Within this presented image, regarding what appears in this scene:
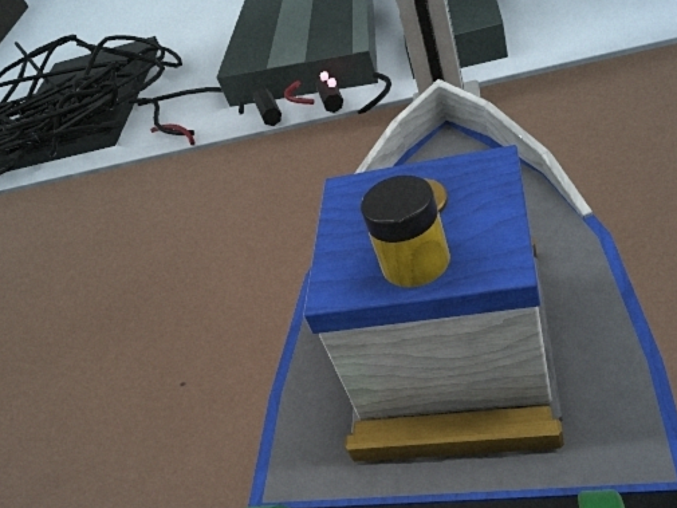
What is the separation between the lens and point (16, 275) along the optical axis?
0.694 metres

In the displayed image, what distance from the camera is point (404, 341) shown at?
180 mm

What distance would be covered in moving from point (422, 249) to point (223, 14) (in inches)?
37.13

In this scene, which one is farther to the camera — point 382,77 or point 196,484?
point 382,77

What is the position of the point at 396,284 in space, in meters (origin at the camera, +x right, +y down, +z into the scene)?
(0.014, 0.007, 0.173)

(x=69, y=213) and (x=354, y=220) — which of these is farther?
(x=69, y=213)

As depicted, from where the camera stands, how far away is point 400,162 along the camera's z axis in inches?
11.66

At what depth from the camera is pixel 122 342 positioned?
581mm

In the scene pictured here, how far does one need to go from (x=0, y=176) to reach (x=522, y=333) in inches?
32.67

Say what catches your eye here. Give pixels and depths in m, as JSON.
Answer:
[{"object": "boat superstructure", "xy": [440, 252], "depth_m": 0.168}]

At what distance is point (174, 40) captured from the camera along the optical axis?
1005mm

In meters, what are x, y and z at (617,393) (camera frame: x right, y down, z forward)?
(0.075, 0.038, 0.194)

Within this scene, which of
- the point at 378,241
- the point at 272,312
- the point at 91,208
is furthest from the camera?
the point at 91,208

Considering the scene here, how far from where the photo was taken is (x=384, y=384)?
0.635 ft

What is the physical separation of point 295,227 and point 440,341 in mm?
450

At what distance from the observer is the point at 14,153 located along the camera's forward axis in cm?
86.0

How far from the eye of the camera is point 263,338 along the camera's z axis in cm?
53.9

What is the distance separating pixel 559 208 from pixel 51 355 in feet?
1.561
